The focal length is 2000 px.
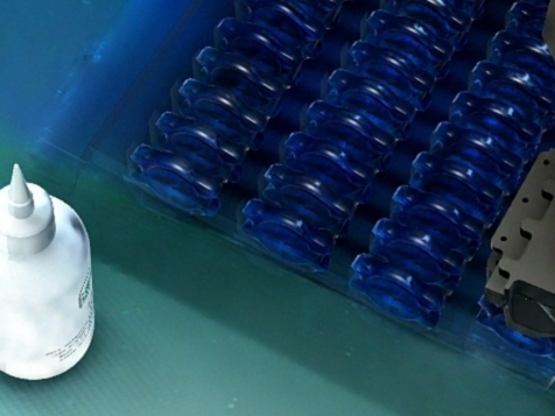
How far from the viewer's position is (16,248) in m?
0.816

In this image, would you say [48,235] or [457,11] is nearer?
[48,235]

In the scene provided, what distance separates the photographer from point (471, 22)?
0.983m

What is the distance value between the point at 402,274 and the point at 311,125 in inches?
4.02

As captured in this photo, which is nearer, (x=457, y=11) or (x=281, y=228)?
(x=281, y=228)

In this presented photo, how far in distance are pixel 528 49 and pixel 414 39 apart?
5.5cm

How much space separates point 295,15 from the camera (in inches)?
38.15

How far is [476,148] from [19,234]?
24.1cm

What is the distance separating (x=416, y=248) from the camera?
2.986ft

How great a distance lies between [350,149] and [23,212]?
8.04 inches

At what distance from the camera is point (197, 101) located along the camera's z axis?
0.949 metres

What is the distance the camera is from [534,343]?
34.64 inches

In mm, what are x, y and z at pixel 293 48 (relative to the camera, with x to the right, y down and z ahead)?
(8, -77, 963)

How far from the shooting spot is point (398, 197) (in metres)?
0.926

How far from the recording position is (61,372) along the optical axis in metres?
0.895

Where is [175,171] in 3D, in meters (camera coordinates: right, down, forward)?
(-0.047, -0.017, 0.919)

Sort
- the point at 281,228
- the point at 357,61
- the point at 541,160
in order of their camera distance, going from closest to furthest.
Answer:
1. the point at 541,160
2. the point at 281,228
3. the point at 357,61
